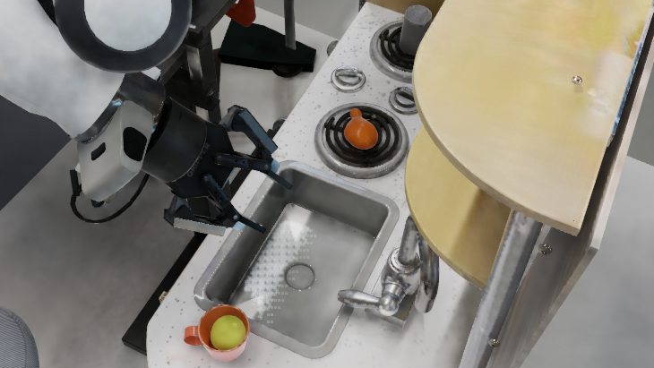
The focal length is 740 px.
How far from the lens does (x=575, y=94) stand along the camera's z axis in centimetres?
53.3

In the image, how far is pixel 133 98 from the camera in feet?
2.14

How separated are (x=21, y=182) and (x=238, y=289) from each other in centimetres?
90.6

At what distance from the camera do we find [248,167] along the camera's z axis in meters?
0.75

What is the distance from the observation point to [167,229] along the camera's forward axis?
160.4 centimetres

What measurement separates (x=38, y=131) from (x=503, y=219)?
1.38m

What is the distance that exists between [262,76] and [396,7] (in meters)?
0.74

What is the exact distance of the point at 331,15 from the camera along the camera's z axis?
2.04 metres

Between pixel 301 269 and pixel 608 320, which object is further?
pixel 608 320

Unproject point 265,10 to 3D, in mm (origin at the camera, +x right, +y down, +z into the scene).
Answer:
(-170, -481, 2041)

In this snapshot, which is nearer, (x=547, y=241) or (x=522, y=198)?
(x=522, y=198)

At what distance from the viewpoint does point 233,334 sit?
807 millimetres

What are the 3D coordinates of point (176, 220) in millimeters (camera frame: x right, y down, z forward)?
(-149, 36, 729)

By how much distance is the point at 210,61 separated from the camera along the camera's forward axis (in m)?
1.20

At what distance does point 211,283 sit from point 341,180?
0.23 metres

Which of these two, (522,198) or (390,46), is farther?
(390,46)

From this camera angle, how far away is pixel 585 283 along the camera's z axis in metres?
1.57
